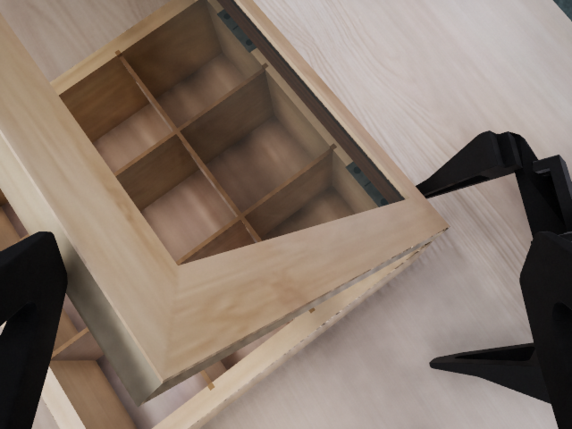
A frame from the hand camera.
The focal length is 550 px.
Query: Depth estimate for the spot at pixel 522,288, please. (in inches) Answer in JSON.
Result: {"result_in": 5}
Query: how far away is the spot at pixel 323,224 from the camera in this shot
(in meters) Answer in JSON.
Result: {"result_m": 0.20}
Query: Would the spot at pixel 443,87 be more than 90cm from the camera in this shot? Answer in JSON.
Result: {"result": false}
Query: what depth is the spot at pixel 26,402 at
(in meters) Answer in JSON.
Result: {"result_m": 0.10}
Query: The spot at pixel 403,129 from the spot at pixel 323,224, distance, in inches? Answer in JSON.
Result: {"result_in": 9}
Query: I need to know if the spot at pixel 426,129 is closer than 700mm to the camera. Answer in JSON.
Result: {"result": true}
